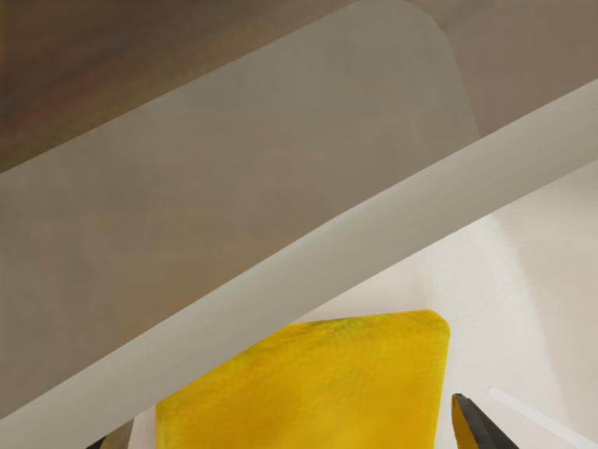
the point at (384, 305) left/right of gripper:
right
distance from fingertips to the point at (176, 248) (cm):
6
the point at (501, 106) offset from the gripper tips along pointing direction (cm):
8
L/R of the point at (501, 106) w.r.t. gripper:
right
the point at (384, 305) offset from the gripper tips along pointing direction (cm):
4
